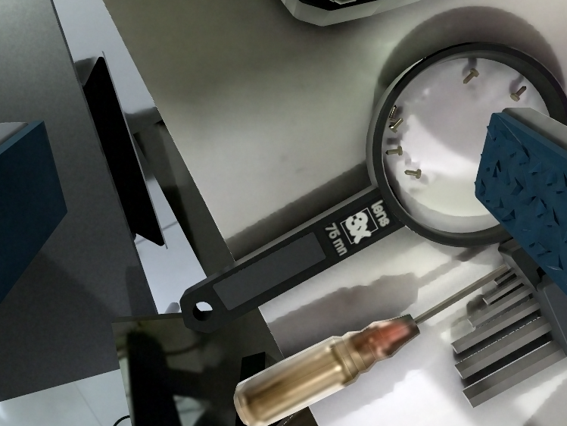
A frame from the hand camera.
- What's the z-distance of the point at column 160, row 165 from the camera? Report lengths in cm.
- Roughly 70.0 cm from the viewpoint.
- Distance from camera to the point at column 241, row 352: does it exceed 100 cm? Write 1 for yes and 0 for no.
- 0
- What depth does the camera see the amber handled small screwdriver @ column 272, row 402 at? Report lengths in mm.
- Maybe 202 mm.
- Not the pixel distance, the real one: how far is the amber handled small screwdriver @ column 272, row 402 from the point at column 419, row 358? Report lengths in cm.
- I'd say 7.5 cm.
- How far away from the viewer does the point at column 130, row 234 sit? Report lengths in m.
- The depth is 0.617 m.
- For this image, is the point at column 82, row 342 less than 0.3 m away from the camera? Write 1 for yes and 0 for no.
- 0
